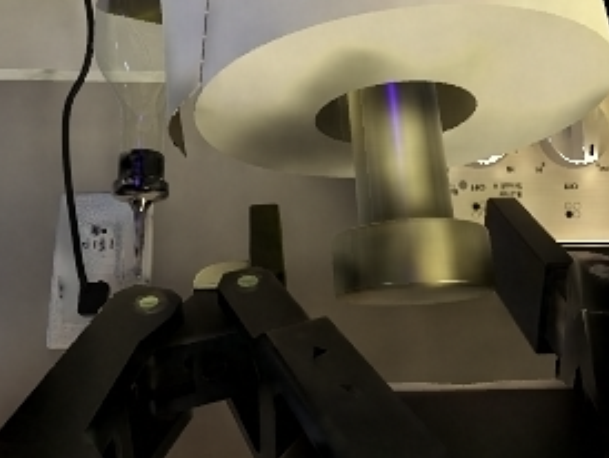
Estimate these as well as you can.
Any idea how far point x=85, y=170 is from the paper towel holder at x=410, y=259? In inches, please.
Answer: Approximately 17.3 inches.
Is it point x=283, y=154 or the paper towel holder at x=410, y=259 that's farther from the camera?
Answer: Point x=283, y=154.
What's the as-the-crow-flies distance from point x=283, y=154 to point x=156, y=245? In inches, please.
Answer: Approximately 13.9 inches.
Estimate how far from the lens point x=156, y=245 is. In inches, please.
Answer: Approximately 20.2 inches.
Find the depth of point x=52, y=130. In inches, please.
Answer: Approximately 20.4 inches.
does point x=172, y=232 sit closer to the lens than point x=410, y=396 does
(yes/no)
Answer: No.
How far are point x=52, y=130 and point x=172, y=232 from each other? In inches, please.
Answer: Approximately 5.4 inches.
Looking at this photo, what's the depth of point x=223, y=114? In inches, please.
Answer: Approximately 5.9 inches.
